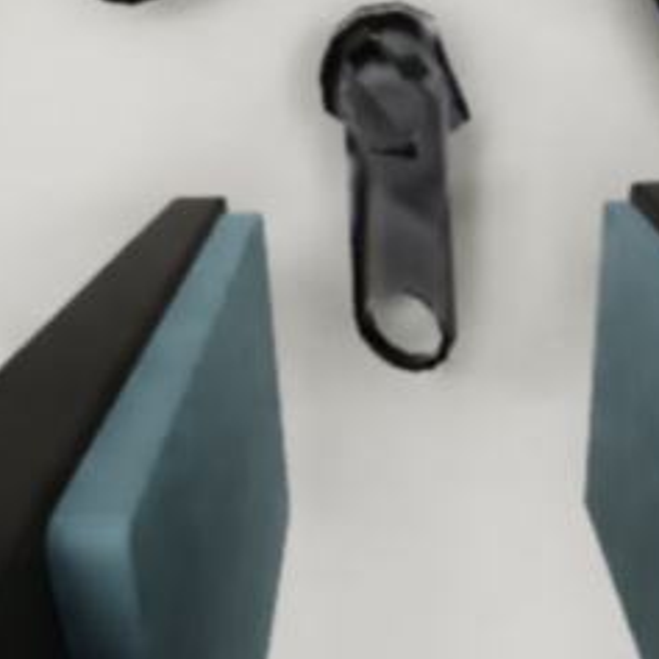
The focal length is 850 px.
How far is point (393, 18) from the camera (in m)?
0.070
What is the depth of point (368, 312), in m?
0.085
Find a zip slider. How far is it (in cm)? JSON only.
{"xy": [399, 157], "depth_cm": 7.3}
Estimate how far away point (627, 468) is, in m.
0.061
